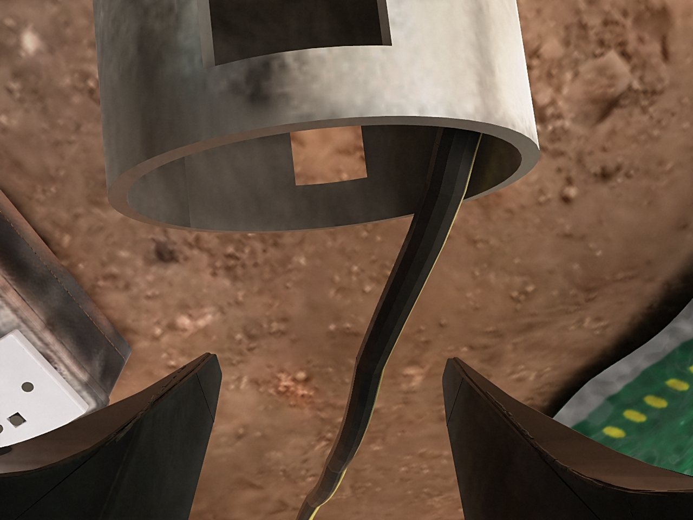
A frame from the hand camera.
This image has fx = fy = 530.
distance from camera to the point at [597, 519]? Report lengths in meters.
The point at [597, 519] appears at a camera distance of 0.066 meters.
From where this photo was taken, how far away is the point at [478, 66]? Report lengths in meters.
The point at [478, 66] lies at roughly 0.057 meters from the camera.
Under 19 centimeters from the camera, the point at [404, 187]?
Yes.
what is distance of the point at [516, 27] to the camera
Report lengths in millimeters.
Looking through the camera, the point at [516, 27] is about 66 millimeters away.
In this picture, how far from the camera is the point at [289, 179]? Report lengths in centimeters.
From the viewpoint of this photo, the point at [289, 179] is 10.8 centimeters away.
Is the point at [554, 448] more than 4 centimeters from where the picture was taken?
Yes.
